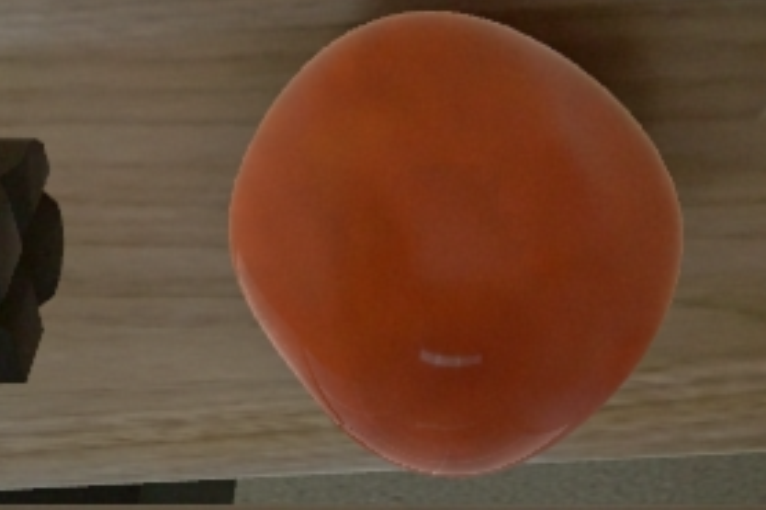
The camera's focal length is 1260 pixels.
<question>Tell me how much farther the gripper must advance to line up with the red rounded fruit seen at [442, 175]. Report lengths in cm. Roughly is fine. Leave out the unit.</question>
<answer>1</answer>
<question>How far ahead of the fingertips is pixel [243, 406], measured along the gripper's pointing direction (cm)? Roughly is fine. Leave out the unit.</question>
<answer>6</answer>
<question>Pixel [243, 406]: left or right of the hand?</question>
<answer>left</answer>
